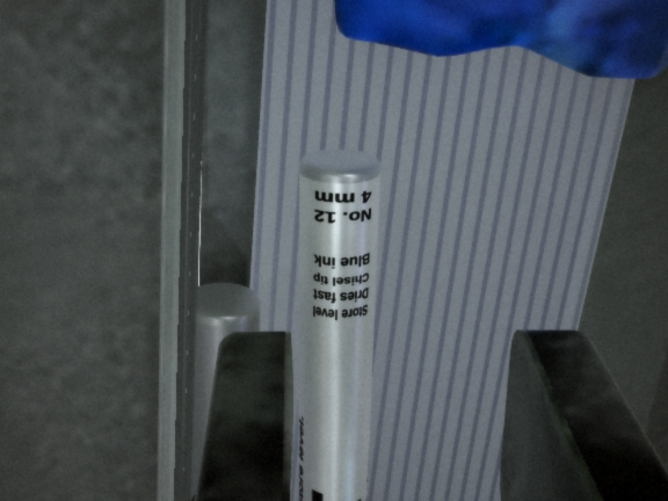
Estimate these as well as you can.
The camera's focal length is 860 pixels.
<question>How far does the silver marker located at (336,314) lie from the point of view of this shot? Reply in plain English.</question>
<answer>138mm, roughly.</answer>
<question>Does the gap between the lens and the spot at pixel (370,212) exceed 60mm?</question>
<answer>yes</answer>
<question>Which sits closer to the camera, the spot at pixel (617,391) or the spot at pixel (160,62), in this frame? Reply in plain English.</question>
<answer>The spot at pixel (617,391) is nearer the lens.</answer>
